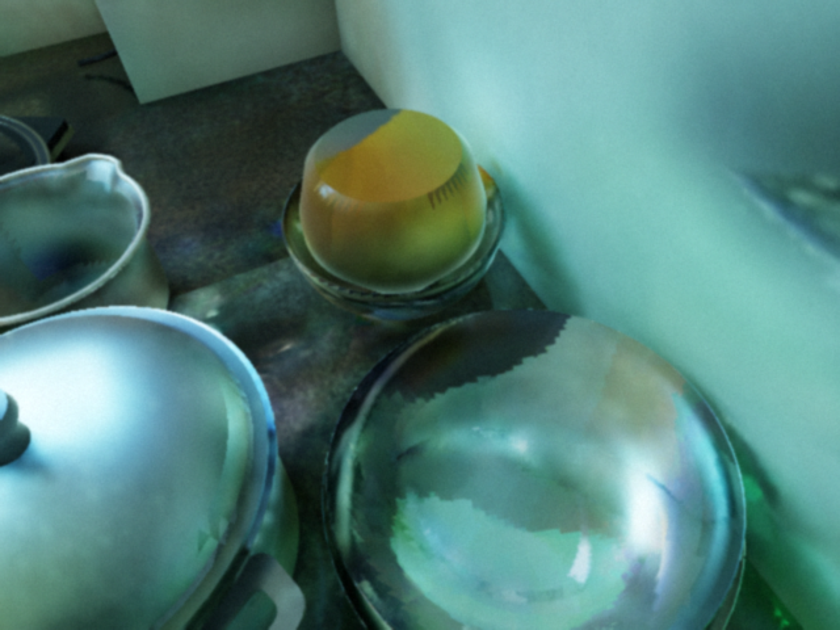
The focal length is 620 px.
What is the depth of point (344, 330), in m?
0.560
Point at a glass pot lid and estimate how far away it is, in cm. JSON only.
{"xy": [30, 138], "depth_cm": 70.3}
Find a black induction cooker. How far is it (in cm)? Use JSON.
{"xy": [53, 137], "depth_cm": 70.7}
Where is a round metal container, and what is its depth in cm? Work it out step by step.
Location: (622, 484)
Edge pixels: (327, 469), (739, 469)
Size in the image = 739 - 327 = 412 px
Real size ≈ 24.3 cm
Distance from the camera = focal length * real size / size in the image = 620 * 24.3 / 412 = 36.6 cm
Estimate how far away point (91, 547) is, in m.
0.277
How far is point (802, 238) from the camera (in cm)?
29.1
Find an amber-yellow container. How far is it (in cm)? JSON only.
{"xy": [397, 205], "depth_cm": 45.6}
